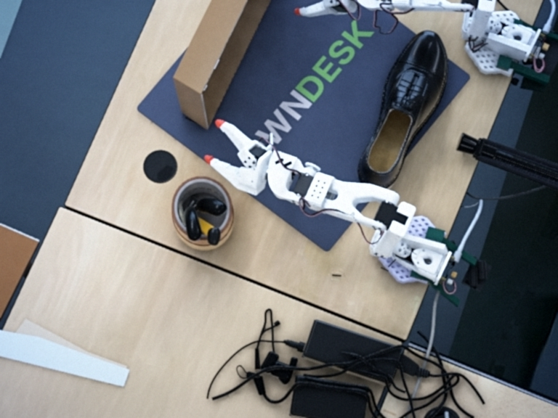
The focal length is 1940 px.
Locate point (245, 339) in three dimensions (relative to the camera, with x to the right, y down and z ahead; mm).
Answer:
(-53, 206, 3062)

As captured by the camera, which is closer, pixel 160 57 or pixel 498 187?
pixel 160 57

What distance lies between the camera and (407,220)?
9.436 feet

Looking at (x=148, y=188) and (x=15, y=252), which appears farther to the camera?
(x=15, y=252)

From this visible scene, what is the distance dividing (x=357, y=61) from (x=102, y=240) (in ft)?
1.66

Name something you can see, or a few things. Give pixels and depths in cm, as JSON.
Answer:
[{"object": "black shoe", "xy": [409, 100], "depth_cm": 304.6}, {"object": "cardboard box", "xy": [220, 62], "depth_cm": 315.0}, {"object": "black power adapter", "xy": [328, 340], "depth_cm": 303.0}, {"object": "folded stand", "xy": [487, 152], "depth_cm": 309.5}, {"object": "white strip", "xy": [38, 347], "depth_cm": 305.3}, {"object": "black round cable hole cover", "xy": [163, 167], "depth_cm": 311.9}]

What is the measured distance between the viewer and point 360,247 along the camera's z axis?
121.85 inches

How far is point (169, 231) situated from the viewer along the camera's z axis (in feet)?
10.16

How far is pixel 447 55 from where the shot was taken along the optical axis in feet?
10.38

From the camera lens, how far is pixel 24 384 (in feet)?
9.99

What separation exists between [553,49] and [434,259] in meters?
0.43

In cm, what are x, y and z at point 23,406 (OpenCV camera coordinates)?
(-40.0, 30.9, 303.7)

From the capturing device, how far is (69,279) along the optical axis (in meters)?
3.08

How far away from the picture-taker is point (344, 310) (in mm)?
3074

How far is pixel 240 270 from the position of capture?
3.08 metres

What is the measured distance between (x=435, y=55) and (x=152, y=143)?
476 millimetres

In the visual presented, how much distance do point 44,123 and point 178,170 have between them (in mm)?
844

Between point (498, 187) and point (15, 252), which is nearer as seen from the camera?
point (15, 252)
